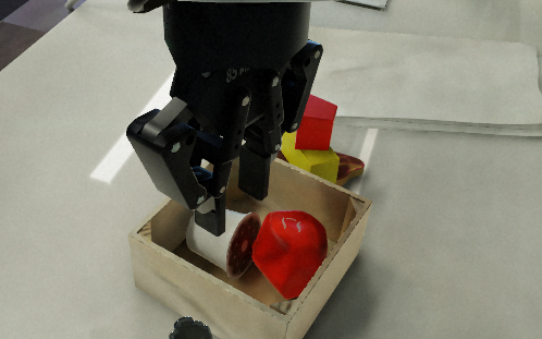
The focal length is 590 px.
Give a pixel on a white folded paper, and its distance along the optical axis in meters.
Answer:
(439, 95), 0.652 meters

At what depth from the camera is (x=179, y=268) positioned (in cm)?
40.1

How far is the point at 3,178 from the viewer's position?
0.531 metres

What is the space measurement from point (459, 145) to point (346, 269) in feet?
0.716

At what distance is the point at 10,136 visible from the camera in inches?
22.54

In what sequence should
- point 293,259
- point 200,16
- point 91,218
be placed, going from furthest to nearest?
point 91,218
point 293,259
point 200,16

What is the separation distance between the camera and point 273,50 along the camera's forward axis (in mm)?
275

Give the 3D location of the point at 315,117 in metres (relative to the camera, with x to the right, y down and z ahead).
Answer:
(0.037, -0.044, 0.498)

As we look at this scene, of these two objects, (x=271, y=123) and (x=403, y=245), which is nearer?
(x=271, y=123)

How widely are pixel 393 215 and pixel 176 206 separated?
0.653 ft

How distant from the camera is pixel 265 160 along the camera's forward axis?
0.372 meters

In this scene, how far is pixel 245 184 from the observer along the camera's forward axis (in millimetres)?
397

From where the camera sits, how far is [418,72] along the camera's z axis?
2.248 ft

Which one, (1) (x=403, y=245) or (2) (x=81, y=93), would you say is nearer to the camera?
(1) (x=403, y=245)

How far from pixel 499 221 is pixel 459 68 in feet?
0.774

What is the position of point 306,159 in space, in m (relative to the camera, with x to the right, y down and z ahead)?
(0.031, -0.008, 0.518)

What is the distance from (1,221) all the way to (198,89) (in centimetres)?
29.2

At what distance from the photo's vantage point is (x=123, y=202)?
52.0 centimetres
